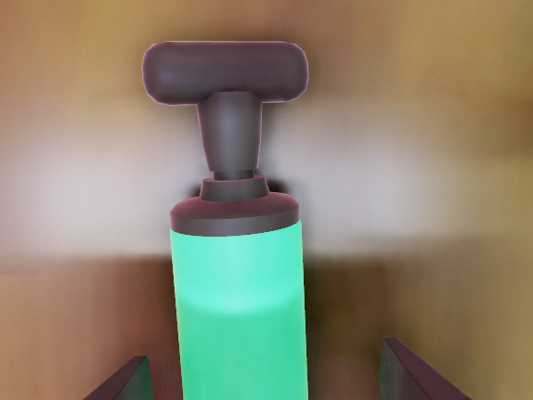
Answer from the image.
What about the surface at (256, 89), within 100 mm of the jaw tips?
Yes.
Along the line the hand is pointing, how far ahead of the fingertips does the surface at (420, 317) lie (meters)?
I'd say 0.017 m.
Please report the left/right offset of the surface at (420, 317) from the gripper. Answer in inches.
My estimate is 1.6 in right.
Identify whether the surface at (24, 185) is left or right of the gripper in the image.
Should be left.
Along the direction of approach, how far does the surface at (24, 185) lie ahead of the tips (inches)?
1.1 in or so.
